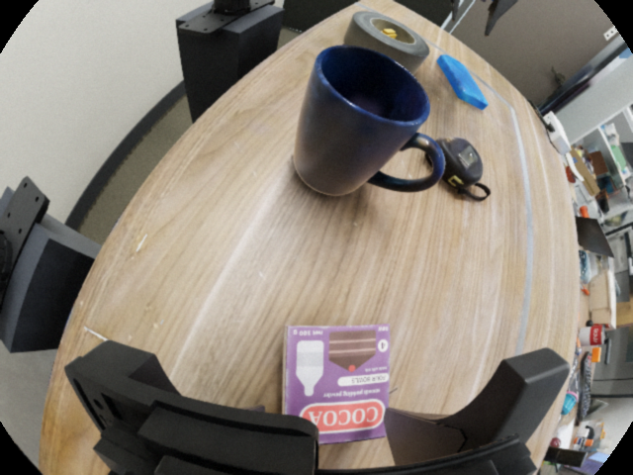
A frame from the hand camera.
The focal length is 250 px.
I'm trying to figure out if the point at 311,170 or the blue block at 463,91 is closer to the camera. Which? -> The point at 311,170.
I'm trying to figure out if the dark blue cup at 336,109 or the black tape measure at 457,164 is closer to the camera. Which? -> The dark blue cup.
I'm trying to figure out if the point at 231,409 or the point at 431,333 is closer to the camera. Which? -> The point at 231,409.
I'm trying to figure out if the point at 286,408 or the point at 228,302 is closer to the camera. Which? -> The point at 286,408.
I'm trying to figure out if the point at 104,167 or the point at 313,34 is closer to the camera. Which? -> The point at 313,34.
what is distance between the dark blue cup at 336,109 and the black tape measure at 457,164
Use metres. -> 0.180 m.
Between the point at 228,302 and the point at 104,167, how far is it? Use metres. -> 1.263 m.
Find the distance between the point at 286,408 and the blue block at 463,91. Use metres. -> 0.497 m.
